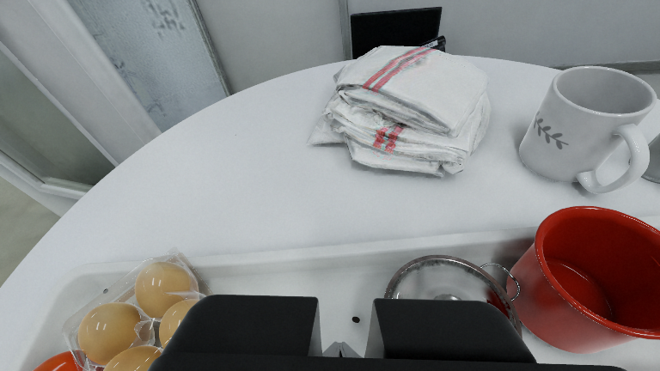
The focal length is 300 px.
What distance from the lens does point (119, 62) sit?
32.75 inches

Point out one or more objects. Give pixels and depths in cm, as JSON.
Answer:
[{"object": "white towels", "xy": [414, 145], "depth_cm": 33.5}, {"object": "white mug", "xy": [592, 125], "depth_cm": 27.4}, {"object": "towel", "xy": [421, 90], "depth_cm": 33.7}, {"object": "small steel pot", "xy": [492, 281], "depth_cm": 23.6}]

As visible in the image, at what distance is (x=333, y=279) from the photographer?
0.962 ft

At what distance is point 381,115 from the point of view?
1.163 ft

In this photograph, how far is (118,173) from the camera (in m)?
0.44

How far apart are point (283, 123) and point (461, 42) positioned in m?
0.52

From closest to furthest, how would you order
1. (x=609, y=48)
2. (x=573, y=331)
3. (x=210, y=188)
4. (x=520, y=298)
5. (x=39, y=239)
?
1. (x=573, y=331)
2. (x=520, y=298)
3. (x=210, y=188)
4. (x=609, y=48)
5. (x=39, y=239)

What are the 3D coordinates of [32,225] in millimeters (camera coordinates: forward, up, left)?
(1377, -185, 1381)

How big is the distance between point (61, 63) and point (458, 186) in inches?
25.68

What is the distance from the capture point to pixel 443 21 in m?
0.68

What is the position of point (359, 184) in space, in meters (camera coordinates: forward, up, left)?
(0.371, 0.002, -0.037)

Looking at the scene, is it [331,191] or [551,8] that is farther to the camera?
[551,8]

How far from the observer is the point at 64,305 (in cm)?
29.2

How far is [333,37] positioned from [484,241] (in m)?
0.64

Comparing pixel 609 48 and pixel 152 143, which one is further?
pixel 609 48

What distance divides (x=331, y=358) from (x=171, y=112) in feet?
3.52

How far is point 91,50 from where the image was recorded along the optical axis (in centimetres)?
50.1

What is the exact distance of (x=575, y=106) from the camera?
10.80 inches
